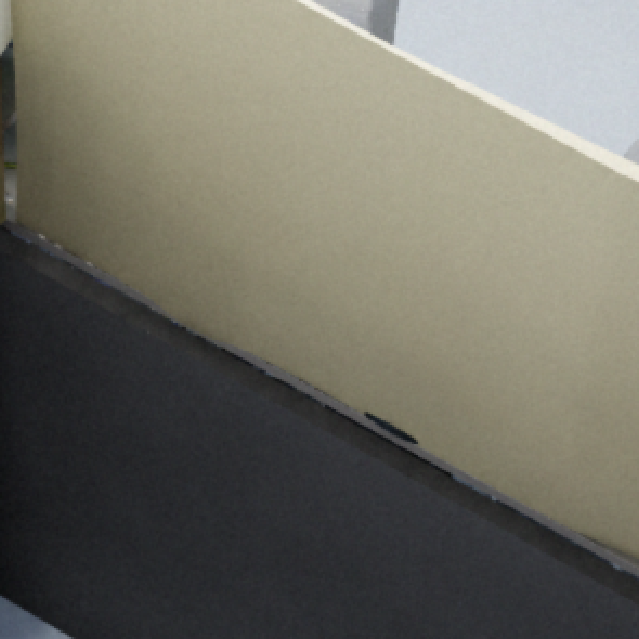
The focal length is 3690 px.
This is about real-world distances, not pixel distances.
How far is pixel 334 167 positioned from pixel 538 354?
0.307m

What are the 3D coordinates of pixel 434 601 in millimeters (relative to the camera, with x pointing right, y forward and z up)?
(141, 4523, -346)

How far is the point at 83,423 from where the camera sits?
4742 mm

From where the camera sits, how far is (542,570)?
14.268ft

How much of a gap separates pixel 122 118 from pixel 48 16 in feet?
0.477

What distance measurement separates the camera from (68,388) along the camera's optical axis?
471.2 cm

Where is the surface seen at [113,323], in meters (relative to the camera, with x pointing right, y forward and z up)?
(-0.253, 4.559, -0.005)

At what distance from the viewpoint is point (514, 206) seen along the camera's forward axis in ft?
12.964

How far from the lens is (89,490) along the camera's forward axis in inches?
190.34

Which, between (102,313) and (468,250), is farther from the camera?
(102,313)

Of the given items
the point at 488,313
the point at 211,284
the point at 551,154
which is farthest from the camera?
the point at 211,284

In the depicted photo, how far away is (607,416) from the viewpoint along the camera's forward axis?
4113 mm

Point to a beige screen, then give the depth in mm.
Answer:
[380, 265], 4185 mm

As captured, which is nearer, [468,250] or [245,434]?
[468,250]

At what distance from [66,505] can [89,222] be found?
535 millimetres

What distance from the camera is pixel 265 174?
4198 mm

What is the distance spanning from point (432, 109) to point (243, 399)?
0.689 metres

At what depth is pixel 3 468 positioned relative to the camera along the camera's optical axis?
4.929 metres
